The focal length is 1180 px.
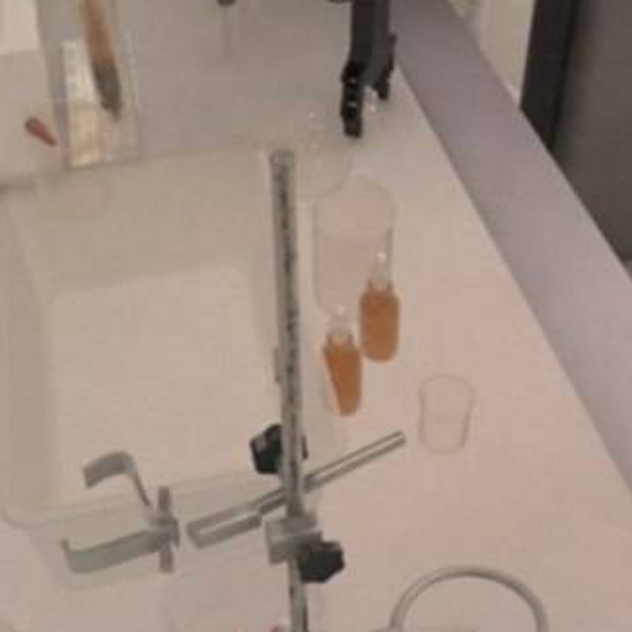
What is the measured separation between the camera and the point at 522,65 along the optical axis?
8.594 feet

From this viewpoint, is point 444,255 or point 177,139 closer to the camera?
point 444,255

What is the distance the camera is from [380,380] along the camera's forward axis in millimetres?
981

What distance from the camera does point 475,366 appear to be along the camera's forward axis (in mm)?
991

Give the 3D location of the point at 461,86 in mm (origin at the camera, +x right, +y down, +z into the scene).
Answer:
(158, -249, 1278)

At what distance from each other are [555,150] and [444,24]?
26.3cm

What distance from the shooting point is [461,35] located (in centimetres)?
134.7

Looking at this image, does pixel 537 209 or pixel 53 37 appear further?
pixel 53 37

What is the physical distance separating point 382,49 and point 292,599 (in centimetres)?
70.1

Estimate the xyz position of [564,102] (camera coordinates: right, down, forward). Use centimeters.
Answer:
(31.0, -26.7, 147.1)

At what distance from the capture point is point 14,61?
1059 mm

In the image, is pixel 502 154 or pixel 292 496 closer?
pixel 292 496

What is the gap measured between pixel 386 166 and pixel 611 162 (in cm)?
47.3

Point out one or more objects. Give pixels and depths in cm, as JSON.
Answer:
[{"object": "small clear cup", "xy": [452, 422], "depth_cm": 89.5}]

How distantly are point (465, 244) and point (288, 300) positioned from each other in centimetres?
66.6

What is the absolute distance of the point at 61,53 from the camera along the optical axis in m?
1.320

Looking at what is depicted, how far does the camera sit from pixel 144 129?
4.005ft

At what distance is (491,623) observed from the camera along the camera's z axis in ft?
2.712
